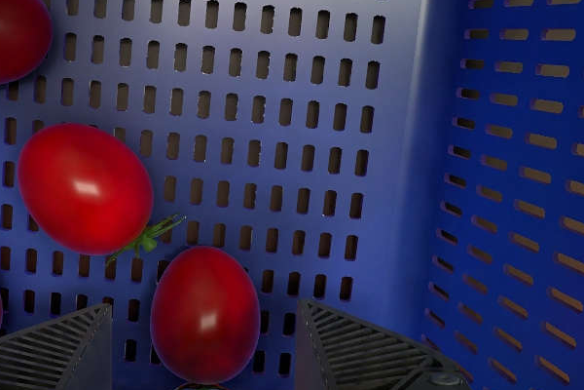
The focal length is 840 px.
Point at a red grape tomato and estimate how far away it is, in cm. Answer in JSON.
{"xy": [60, 162], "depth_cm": 20.1}
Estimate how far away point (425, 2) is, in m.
0.222
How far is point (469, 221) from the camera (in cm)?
20.5
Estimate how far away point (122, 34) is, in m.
0.223
